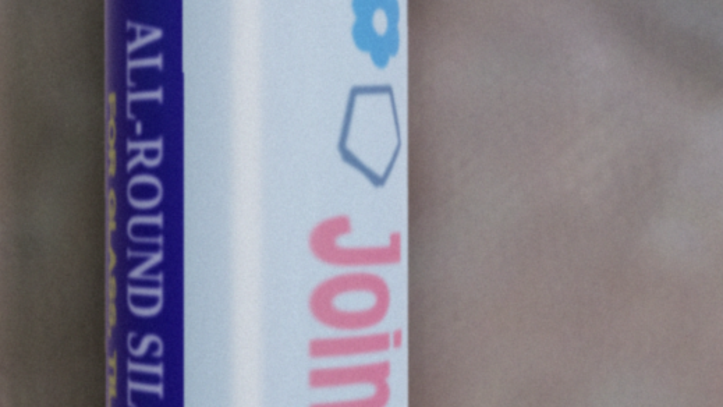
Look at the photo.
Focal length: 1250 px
Could you estimate how far the surface at <243, 372> is from the camera? (in metres) Tell me briefly.

From the lens, the surface at <243, 372> is about 0.173 m away.

I'd like the distance from the camera to the surface at <243, 35>. (in metres) Tell me briefly.

The surface at <243, 35> is at a depth of 0.173 m.

how far the surface at <289, 266> from the surface at <126, 49>
(in metres) Tell me briefly.

Between the surface at <289, 266> and the surface at <126, 49>, the distance is 0.040 m.

